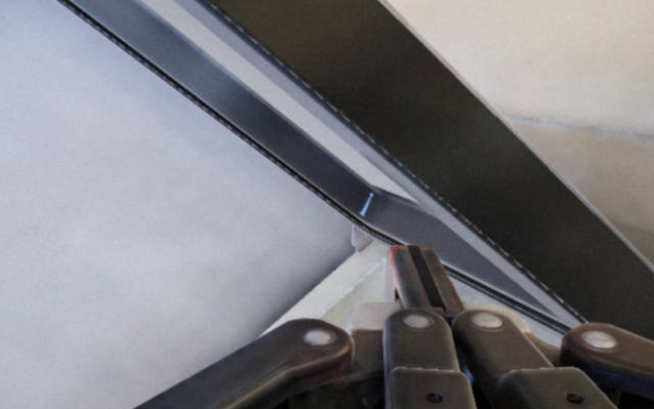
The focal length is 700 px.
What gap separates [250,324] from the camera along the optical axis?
543 mm

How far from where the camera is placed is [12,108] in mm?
433

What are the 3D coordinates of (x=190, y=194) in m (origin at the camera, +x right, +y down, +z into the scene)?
(-0.098, -0.007, 0.497)

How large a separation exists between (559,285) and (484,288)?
12.9cm

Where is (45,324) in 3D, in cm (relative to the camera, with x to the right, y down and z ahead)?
(-19.3, 8.2, 47.3)

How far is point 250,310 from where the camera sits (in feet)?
1.774

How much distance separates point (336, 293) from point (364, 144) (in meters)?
0.307

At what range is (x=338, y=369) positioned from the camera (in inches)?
4.49

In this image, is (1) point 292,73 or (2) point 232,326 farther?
(2) point 232,326

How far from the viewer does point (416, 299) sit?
138 millimetres

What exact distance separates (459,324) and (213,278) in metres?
0.412

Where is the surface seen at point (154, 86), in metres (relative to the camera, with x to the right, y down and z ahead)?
(-0.117, -0.080, 0.469)

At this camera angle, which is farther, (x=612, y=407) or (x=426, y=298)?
(x=426, y=298)

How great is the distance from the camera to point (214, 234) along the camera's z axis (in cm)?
51.3

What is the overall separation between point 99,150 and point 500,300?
27.5 centimetres

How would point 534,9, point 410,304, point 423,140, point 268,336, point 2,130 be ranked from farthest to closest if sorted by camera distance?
point 534,9, point 2,130, point 423,140, point 410,304, point 268,336

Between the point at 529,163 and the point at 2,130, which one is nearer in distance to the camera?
the point at 529,163

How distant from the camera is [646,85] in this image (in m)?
0.340

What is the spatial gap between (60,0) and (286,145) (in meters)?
0.155

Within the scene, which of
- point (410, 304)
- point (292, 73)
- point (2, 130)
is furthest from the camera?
point (2, 130)

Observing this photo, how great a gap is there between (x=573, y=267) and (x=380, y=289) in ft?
0.908

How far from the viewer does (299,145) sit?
0.442m

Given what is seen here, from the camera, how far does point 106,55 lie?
0.450 m
